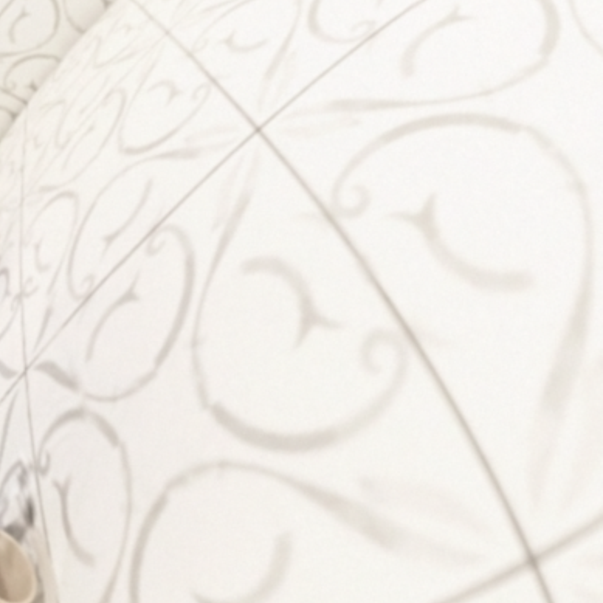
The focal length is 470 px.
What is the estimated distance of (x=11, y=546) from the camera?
468 millimetres

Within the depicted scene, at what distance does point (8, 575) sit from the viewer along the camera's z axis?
1.495ft

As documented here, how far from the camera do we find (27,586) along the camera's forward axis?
44.4 centimetres

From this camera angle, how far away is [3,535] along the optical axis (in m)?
0.462

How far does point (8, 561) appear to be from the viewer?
463 millimetres
